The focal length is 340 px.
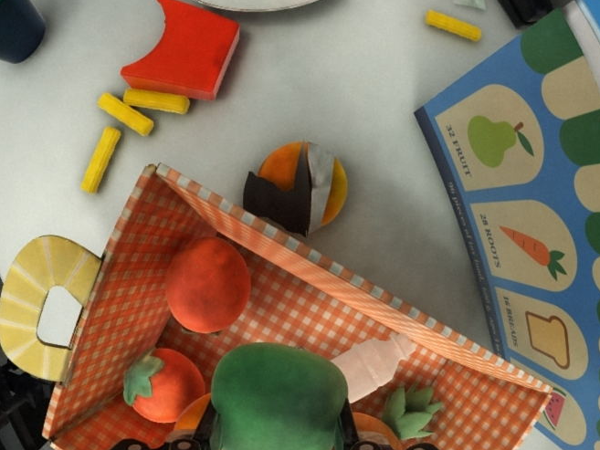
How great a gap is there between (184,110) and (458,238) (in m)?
0.232

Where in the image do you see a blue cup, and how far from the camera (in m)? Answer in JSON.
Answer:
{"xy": [12, 23], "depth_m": 0.168}

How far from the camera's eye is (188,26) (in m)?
0.202

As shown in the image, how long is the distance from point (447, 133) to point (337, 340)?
16.7 cm

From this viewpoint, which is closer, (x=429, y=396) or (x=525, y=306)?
(x=525, y=306)

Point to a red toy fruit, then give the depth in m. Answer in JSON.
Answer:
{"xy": [220, 270], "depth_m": 0.173}

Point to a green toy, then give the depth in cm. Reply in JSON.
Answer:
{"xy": [260, 392], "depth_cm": 11.5}

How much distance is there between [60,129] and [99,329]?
0.606ft

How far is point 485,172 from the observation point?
188 millimetres

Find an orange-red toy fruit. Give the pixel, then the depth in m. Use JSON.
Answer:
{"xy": [155, 373], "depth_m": 0.175}

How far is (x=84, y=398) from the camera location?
0.514 ft

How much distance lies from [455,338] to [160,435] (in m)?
0.198

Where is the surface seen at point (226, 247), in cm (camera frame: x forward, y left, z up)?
(18.3, 4.0, -1.3)

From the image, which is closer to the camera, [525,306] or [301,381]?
[301,381]

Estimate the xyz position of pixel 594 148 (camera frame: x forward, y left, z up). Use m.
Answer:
(0.100, -0.123, 0.033)

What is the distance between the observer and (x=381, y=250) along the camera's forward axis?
244 millimetres

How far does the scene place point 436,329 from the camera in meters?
0.145

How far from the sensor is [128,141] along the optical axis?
230mm

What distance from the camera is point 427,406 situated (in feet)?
0.674

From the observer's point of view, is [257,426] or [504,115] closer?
[257,426]

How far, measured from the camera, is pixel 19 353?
0.388 feet
